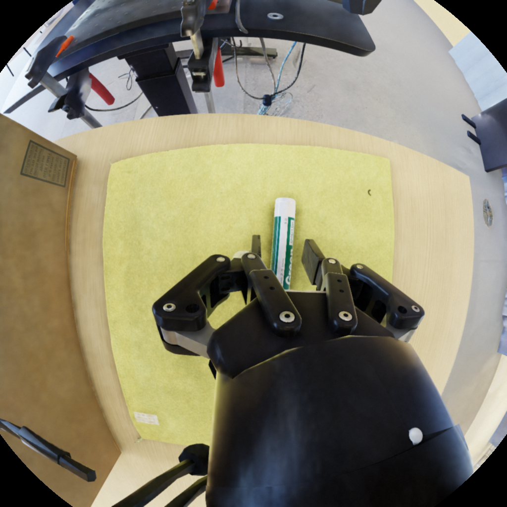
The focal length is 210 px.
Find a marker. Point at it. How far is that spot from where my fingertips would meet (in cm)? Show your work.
Where the fingertips would meet: at (281, 247), depth: about 17.6 cm
Marker: at (287, 209), depth: about 17.6 cm
Forward = object depth - fingertip depth = 17.6 - 17.6 = 0.0 cm
Right of the fingertips: about 0.6 cm
Down from the fingertips: about -3.2 cm
Straight-line distance = sqrt(forward^2 + right^2 + down^2) = sqrt(0.0^2 + 0.6^2 + (-3.2)^2) = 3.3 cm
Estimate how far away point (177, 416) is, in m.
0.20
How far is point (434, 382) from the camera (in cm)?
21.0
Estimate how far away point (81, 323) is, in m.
0.19
